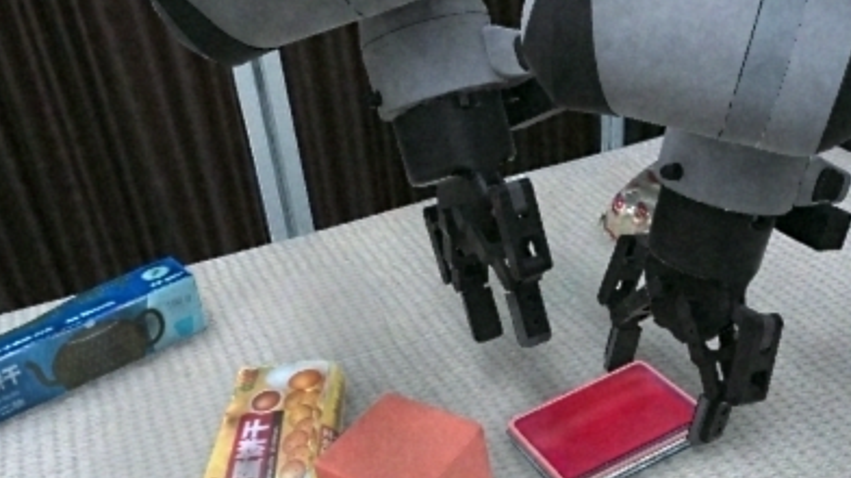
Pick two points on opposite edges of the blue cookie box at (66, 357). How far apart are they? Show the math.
Actual span ≈ 6.3 cm
Opposite edges: (47, 313), (78, 386)
Apparent span = √((78 − 47)² + (386 − 313)²) = 79 px
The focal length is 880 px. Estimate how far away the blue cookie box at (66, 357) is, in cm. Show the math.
Distance from the camera = focal length × actual span / apparent span = 880 × 6.3 / 79 = 70.2 cm
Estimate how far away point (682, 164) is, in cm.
52.6
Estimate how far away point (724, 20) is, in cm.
40.0
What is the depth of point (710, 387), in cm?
55.9
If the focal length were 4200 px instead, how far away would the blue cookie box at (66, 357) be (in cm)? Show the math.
Distance from the camera = focal length × actual span / apparent span = 4200 × 6.3 / 79 = 334.9 cm
